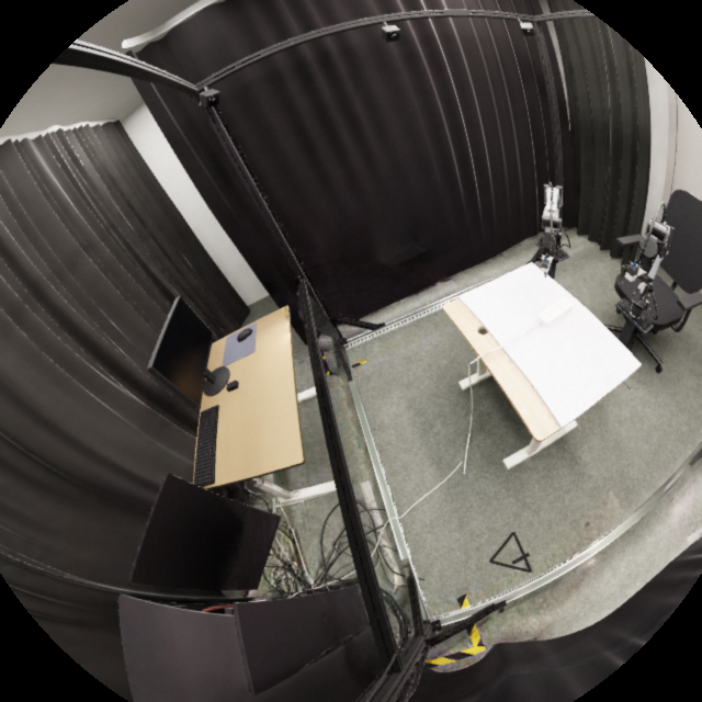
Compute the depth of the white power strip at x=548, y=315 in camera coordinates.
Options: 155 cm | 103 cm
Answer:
103 cm
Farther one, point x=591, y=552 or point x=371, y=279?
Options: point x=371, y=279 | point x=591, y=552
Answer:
point x=371, y=279
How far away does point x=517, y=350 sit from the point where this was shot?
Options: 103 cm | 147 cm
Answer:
103 cm
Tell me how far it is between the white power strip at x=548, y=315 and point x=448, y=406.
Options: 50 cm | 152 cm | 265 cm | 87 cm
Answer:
87 cm
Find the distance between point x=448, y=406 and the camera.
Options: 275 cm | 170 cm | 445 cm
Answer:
170 cm
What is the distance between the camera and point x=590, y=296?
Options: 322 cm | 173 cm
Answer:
173 cm
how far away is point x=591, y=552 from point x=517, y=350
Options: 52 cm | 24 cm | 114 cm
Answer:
114 cm
